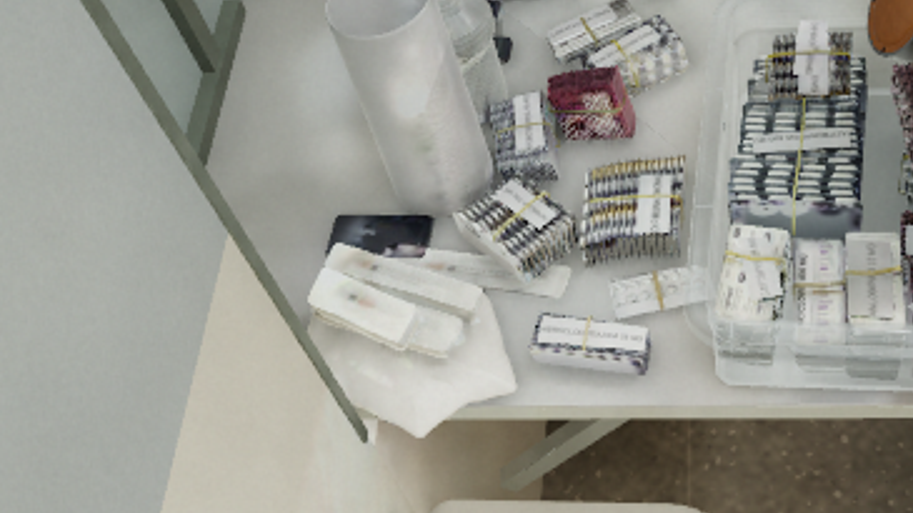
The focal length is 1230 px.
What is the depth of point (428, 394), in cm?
104.4
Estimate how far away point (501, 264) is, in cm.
112.3
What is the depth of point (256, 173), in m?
1.25
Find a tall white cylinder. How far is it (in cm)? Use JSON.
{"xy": [441, 148], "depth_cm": 109.6}
